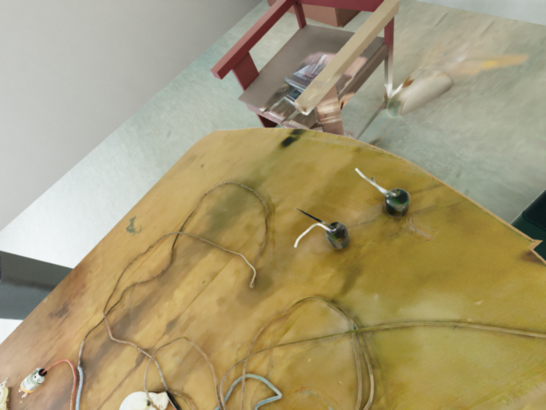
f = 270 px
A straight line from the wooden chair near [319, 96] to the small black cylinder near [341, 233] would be seven hundred sixty-four millimetres long.
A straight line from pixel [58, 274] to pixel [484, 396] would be one thousand three hundred one millimetres long.
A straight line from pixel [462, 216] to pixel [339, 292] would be two hundred twenty-six millimetres long.
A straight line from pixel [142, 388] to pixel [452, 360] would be five hundred two millimetres long.
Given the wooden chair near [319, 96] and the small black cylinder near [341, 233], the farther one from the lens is the wooden chair.
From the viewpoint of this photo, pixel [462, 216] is four hundred seventeen millimetres away.
